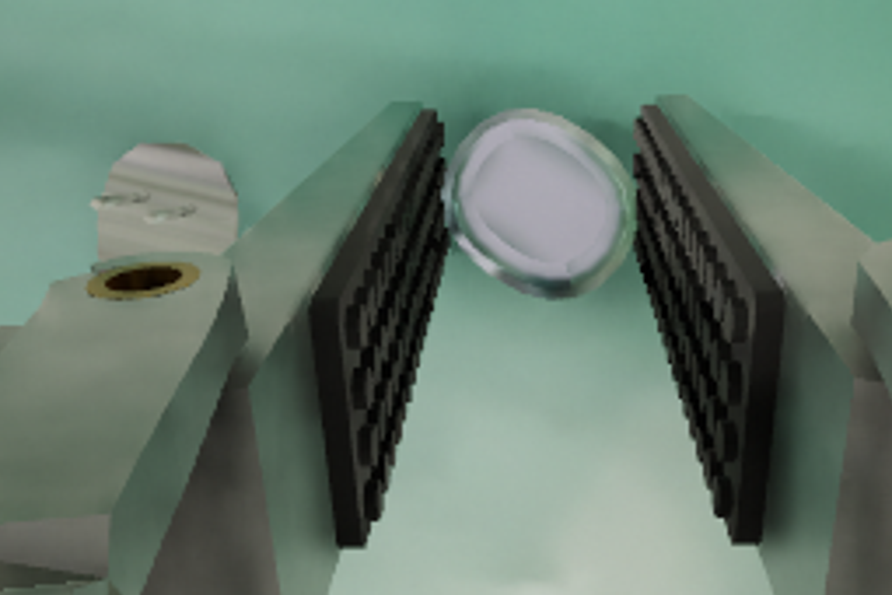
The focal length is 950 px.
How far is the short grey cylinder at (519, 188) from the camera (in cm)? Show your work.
Real size: about 2.7 cm
Edges: (462, 142), (618, 267)
Apparent size = sqrt((618 - 462)^2 + (267 - 142)^2) = 200 px
Depth = focal length * real size / apparent size = 950 * 2.7 / 200 = 12.8 cm
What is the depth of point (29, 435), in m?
0.036
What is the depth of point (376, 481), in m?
0.073
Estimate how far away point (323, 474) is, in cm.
6.7
